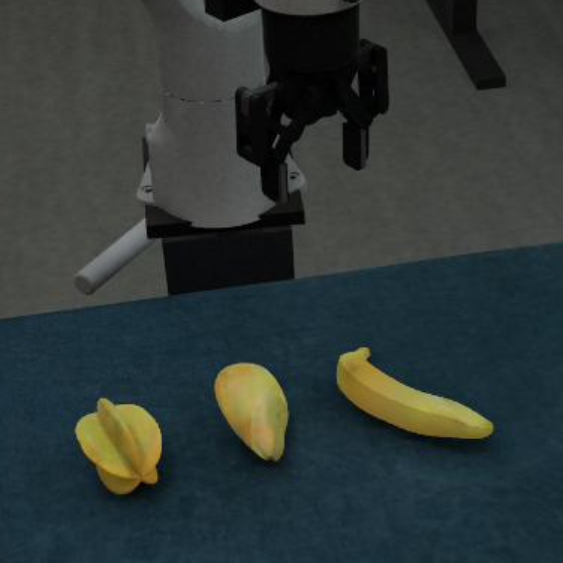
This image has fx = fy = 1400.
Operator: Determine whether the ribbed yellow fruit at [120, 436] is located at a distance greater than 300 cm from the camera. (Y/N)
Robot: N
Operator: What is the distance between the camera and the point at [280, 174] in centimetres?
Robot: 113.2 cm
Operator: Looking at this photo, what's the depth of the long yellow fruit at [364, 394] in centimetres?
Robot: 122.1 cm
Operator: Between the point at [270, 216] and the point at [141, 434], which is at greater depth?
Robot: the point at [270, 216]
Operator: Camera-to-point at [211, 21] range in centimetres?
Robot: 139.1 cm
